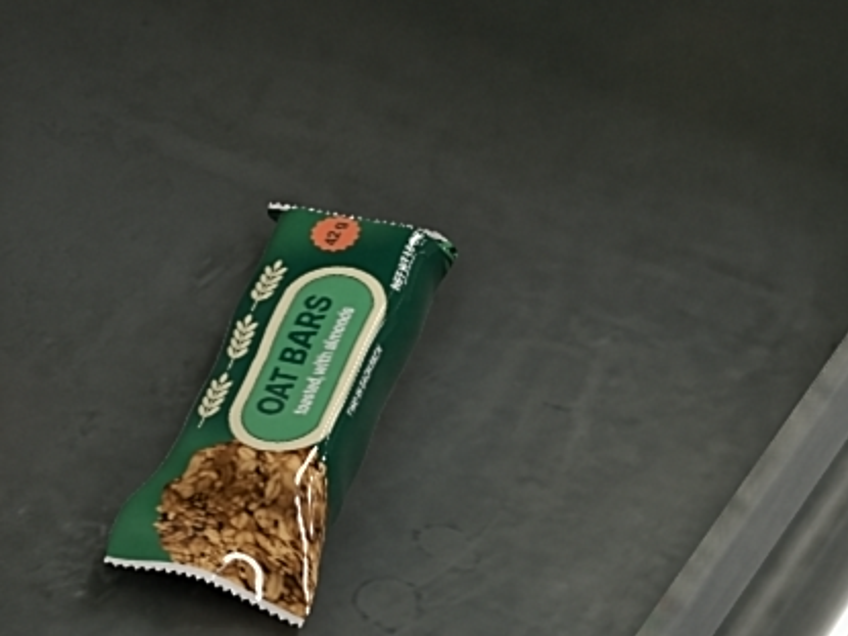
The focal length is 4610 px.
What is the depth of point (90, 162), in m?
1.168
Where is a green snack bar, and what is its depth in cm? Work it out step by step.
Pixel: (254, 416)
Opposite edges: (210, 372), (371, 439)
Apparent size = √((371 - 210)² + (439 - 372)²) = 174 px
Actual size ≈ 4.1 cm
Distance = focal length · actual size / apparent size = 4610 · 4.1 / 174 = 108.6 cm
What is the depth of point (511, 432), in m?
1.107
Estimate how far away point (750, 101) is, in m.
1.132
